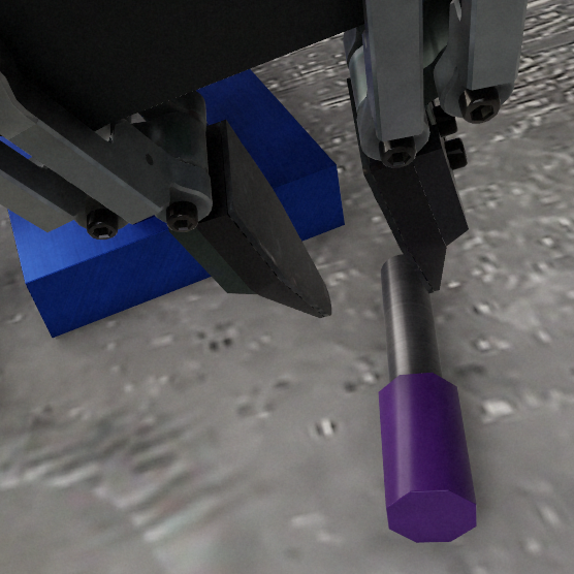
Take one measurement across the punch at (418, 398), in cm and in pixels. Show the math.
Actual size: about 1.7 cm
Endpoints: (378, 403), (458, 394)
Size in pixels = sqrt((458 - 378)^2 + (403 - 394)^2) = 81 px
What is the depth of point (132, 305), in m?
0.244
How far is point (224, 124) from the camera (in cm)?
14.8
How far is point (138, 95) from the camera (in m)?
0.111
